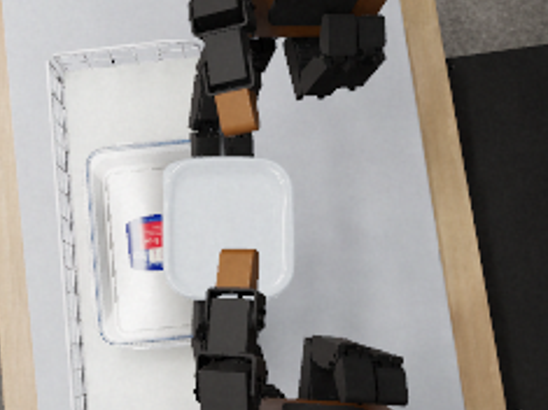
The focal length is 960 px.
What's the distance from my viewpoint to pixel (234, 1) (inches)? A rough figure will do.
26 inches
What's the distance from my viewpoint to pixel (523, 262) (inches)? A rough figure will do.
56 inches
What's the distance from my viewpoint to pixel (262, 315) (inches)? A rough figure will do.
25 inches
